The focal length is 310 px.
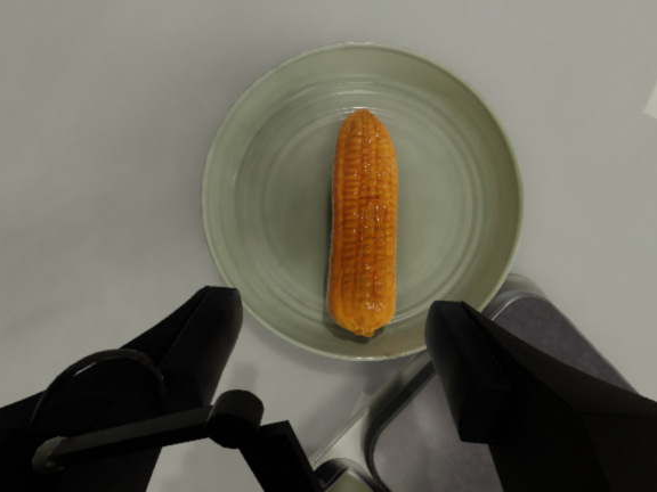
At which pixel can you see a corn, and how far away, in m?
[362,311], 0.162 m

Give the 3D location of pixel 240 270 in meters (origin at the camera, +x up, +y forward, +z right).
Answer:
(-0.015, 0.190, -0.054)

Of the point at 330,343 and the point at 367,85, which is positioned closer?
the point at 330,343

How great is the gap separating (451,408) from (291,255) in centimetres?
13.6

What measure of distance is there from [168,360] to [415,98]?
0.208 meters

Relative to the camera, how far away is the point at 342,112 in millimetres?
210

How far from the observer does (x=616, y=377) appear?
0.558ft

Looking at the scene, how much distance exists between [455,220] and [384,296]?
8.4cm

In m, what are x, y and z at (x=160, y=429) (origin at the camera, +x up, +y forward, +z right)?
(-0.025, 0.043, -0.023)

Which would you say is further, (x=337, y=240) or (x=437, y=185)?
(x=437, y=185)

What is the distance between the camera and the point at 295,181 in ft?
0.674

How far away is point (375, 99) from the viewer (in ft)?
0.688

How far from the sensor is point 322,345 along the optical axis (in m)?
0.180

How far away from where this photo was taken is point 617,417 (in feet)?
0.180

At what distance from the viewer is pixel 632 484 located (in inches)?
1.89

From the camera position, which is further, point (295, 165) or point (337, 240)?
point (295, 165)

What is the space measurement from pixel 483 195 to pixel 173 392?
0.203m

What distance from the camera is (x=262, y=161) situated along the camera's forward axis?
0.675 ft
